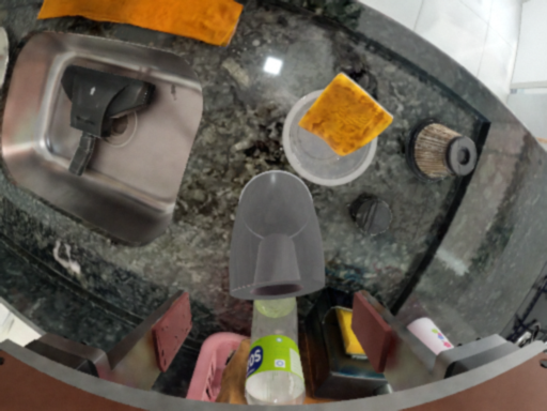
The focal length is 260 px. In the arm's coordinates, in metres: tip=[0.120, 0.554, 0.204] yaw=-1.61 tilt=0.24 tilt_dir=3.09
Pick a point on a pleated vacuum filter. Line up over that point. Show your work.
Pleated vacuum filter: pixel (446, 156)
Going straight down, the gripper lands at: (273, 196)
Gap right in the image ≈ 0.207 m
Gap up in the image ≈ 0.071 m
Image right, in the arm's axes = (cos(yaw), sin(yaw)) = (cos(-1.61), sin(-1.61)) = (-0.039, -0.999)
Image up, in the arm's axes = (-sin(yaw), cos(yaw)) = (0.999, -0.039)
Move = gap right * image right + gap up * image up = 0.207 * (-0.039, -0.999) + 0.071 * (0.999, -0.039) = (0.063, -0.210) m
Goal = tip + move = (0.120, 0.554) + (0.063, -0.210) = (0.183, 0.344) m
Distance to move = sqrt(0.063^2 + (-0.210)^2) = 0.219 m
Lined up before the move (within 0.02 m)? 0.219 >= 0.02, so no
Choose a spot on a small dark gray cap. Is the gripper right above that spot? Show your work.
Small dark gray cap: pixel (374, 211)
Going straight down, the gripper lands at: (273, 196)
Gap right in the image ≈ 0.137 m
Gap up in the image ≈ -0.014 m
Image right, in the arm's axes = (cos(yaw), sin(yaw)) = (cos(-1.61), sin(-1.61)) = (-0.039, -0.999)
Image up, in the arm's axes = (-sin(yaw), cos(yaw)) = (0.999, -0.039)
Move = gap right * image right + gap up * image up = 0.137 * (-0.039, -0.999) + (-0.014) * (0.999, -0.039) = (-0.019, -0.136) m
Goal = tip + move = (0.120, 0.554) + (-0.019, -0.136) = (0.101, 0.418) m
Distance to move = sqrt((-0.019)^2 + (-0.136)^2) = 0.137 m
Lined up (within 0.02 m)? 0.137 >= 0.02, so no
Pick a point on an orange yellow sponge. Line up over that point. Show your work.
Orange yellow sponge: pixel (360, 119)
Going straight down, the gripper lands at: (273, 196)
Gap right in the image ≈ 0.092 m
Gap up in the image ≈ 0.104 m
Image right, in the arm's axes = (cos(yaw), sin(yaw)) = (cos(-1.61), sin(-1.61)) = (-0.039, -0.999)
Image up, in the arm's axes = (-sin(yaw), cos(yaw)) = (0.999, -0.039)
Move = gap right * image right + gap up * image up = 0.092 * (-0.039, -0.999) + 0.104 * (0.999, -0.039) = (0.100, -0.096) m
Goal = tip + move = (0.120, 0.554) + (0.100, -0.096) = (0.220, 0.458) m
Distance to move = sqrt(0.100^2 + (-0.096)^2) = 0.139 m
Lined up before the move (within 0.02 m)? 0.139 >= 0.02, so no
